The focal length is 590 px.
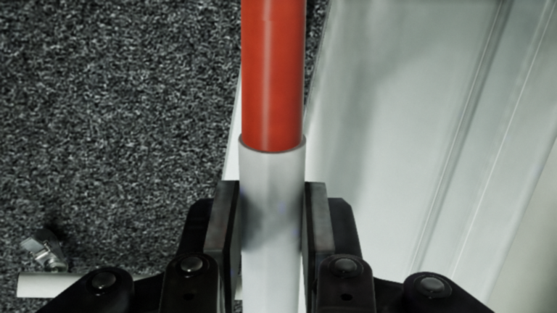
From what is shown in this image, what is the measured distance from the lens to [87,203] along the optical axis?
0.962m

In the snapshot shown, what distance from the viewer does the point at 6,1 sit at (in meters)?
0.800

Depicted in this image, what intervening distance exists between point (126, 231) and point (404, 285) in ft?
3.035

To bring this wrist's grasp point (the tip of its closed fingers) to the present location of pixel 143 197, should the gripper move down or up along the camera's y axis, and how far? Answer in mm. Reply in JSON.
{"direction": "down", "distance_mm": 52}

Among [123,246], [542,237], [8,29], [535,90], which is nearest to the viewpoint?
[535,90]

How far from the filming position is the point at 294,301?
0.595 feet

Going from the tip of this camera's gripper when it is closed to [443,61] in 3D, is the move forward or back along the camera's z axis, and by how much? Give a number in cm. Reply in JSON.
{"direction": "forward", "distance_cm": 5.9}

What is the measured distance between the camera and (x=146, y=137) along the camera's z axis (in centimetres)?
93.3

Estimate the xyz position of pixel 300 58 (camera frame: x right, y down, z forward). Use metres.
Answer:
(0.005, -0.024, 0.147)

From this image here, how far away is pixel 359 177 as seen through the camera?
25.0cm

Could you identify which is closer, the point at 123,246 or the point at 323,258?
the point at 323,258

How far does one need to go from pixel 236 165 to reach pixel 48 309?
626mm

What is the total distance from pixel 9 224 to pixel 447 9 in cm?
89.2

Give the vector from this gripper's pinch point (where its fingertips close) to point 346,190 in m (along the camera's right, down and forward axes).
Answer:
(0.031, -0.002, 0.075)

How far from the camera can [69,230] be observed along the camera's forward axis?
0.977 meters

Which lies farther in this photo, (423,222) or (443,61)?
(423,222)

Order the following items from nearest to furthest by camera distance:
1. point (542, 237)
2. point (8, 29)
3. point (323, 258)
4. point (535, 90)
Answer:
1. point (323, 258)
2. point (535, 90)
3. point (542, 237)
4. point (8, 29)

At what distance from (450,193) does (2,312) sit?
97.4cm

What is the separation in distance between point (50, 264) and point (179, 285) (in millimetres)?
874

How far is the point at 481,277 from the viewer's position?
0.837ft

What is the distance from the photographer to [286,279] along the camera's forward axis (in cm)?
17.4

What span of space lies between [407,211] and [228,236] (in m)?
0.141

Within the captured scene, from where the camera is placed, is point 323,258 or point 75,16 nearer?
point 323,258

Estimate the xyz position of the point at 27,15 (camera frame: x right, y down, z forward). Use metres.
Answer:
(-0.345, -0.194, 0.814)

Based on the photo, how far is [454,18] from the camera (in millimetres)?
228

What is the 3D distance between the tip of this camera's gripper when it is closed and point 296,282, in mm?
23

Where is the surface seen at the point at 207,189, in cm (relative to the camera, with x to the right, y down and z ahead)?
(-12.1, 5.6, 99.9)
